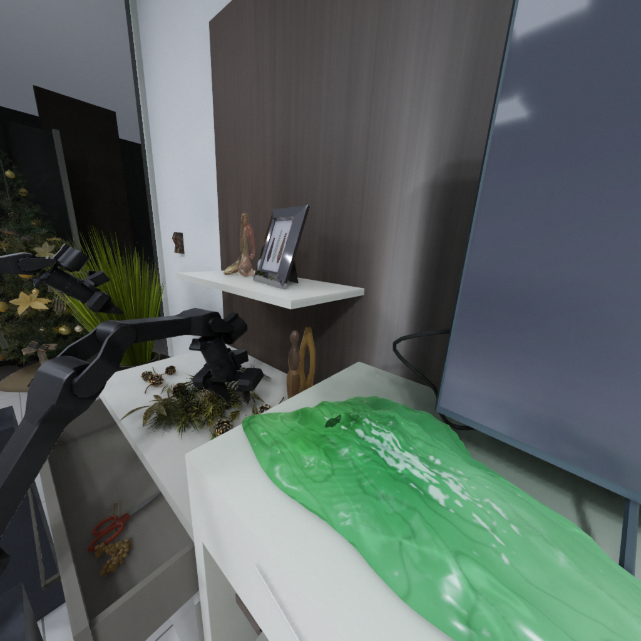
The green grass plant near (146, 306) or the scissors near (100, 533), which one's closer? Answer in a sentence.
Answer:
Looking at the scissors near (100, 533) and the green grass plant near (146, 306), the camera sits closer to the scissors.
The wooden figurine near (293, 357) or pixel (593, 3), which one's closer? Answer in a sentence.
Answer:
Looking at pixel (593, 3) and the wooden figurine near (293, 357), the camera sits closer to pixel (593, 3).
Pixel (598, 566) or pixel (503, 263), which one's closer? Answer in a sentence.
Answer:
Looking at pixel (503, 263) and pixel (598, 566), the camera sits closer to pixel (598, 566).
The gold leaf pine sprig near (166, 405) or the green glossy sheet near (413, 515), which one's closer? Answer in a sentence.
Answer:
Looking at the green glossy sheet near (413, 515) and the gold leaf pine sprig near (166, 405), the camera sits closer to the green glossy sheet.
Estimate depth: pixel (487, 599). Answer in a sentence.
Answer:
Along the camera's viewing axis, pixel (487, 599) is 258 millimetres out.
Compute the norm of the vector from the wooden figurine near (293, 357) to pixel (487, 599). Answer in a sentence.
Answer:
Between the wooden figurine near (293, 357) and pixel (487, 599), the distance is 575 millimetres.
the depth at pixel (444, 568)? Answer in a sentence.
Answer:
Seen from the camera, pixel (444, 568) lies at a depth of 282 millimetres.
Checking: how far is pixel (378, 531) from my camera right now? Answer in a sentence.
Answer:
The scene depth at pixel (378, 531) is 322 millimetres.
